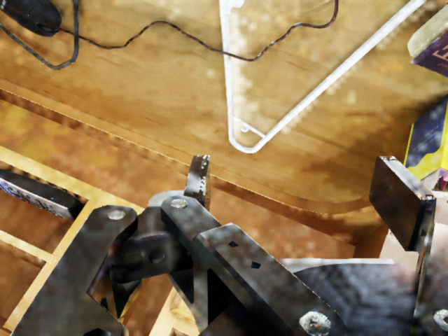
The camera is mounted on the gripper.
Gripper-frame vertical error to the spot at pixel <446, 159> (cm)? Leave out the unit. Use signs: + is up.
-4.6
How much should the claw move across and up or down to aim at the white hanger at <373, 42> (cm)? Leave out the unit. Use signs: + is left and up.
[-9.7, 3.1]
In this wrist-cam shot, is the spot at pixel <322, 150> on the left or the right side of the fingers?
right
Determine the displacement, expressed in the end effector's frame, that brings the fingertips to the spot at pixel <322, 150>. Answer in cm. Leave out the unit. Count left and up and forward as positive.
[-9.7, -11.0, 27.7]
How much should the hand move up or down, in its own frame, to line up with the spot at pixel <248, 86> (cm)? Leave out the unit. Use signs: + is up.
-2.9
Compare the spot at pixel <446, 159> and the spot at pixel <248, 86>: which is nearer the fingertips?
spot at pixel <446, 159>
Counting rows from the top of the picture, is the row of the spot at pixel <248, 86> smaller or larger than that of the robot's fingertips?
smaller
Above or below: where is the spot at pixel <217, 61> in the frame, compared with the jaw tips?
above
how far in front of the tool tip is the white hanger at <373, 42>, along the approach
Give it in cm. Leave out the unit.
17.1
